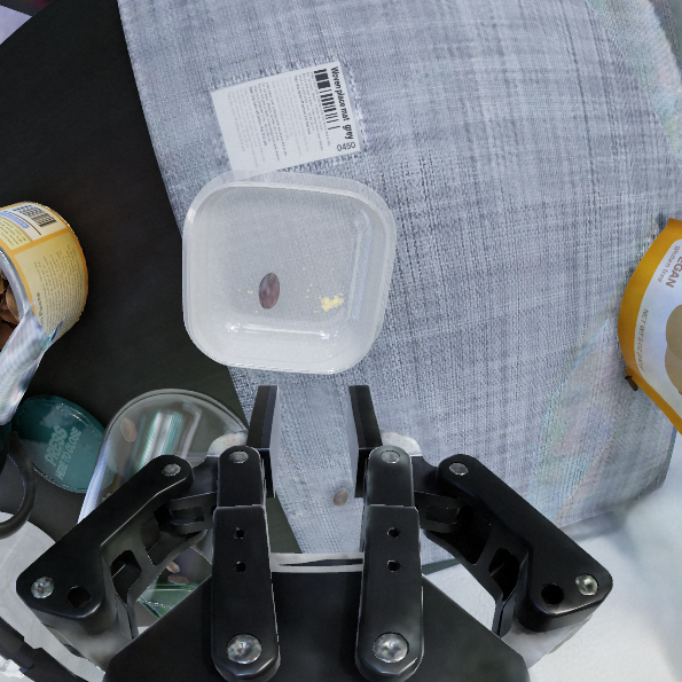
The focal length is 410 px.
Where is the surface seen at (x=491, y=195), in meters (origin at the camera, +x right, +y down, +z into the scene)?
(0.078, -0.074, 0.195)

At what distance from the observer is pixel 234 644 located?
5.5cm

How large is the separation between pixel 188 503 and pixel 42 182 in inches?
7.43

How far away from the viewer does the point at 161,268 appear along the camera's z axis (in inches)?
7.79

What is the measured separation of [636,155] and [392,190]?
158 millimetres

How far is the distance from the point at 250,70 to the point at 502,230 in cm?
14.9

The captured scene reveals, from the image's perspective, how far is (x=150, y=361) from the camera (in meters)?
0.220

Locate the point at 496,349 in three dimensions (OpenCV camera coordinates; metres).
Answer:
(0.092, 0.004, 0.233)

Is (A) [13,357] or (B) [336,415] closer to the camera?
(A) [13,357]

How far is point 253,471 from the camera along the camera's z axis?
10.2cm

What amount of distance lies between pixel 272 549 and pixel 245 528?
25.5 cm

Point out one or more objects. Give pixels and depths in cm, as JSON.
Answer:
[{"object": "yellow open can", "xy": [49, 312], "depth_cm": 15.8}]

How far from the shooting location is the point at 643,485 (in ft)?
0.960

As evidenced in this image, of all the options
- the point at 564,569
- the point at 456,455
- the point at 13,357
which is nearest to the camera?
the point at 564,569

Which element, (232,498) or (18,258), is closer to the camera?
(232,498)

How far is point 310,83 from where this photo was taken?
6.50 inches

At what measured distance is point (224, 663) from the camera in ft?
0.170

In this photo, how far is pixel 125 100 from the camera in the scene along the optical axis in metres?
0.159
